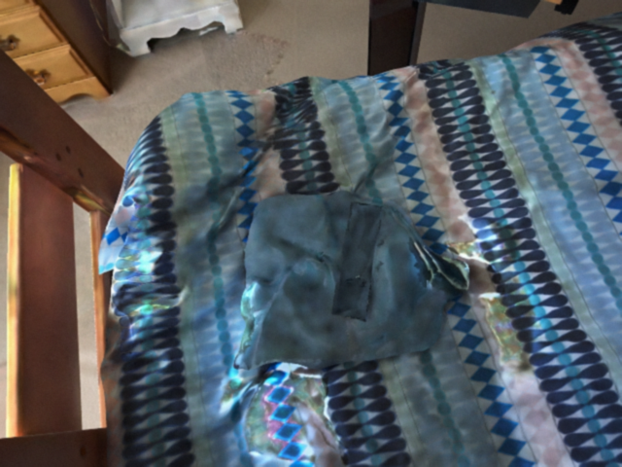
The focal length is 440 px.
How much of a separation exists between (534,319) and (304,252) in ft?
1.199

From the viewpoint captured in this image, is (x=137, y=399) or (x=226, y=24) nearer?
(x=137, y=399)

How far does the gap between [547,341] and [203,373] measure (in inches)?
20.20

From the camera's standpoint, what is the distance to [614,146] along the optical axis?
0.757 m

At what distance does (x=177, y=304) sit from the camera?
2.157ft

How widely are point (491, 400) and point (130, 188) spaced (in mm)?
605

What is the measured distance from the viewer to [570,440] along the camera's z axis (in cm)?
60.7

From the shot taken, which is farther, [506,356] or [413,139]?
[413,139]

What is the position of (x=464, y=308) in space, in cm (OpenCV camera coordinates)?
(23.6, 11.6, 68.3)

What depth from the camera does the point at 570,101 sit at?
0.792 m

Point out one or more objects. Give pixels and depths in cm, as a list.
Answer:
- dark cloth (349, 266): 71.4 cm

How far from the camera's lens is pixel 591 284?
0.684 metres

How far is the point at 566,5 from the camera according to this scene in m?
0.897

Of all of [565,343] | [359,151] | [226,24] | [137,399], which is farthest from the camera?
[226,24]

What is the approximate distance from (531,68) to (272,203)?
1.790ft

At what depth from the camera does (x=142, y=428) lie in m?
0.597

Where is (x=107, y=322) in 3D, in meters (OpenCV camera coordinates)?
(-0.303, 0.132, 0.658)

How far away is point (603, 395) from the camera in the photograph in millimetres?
622
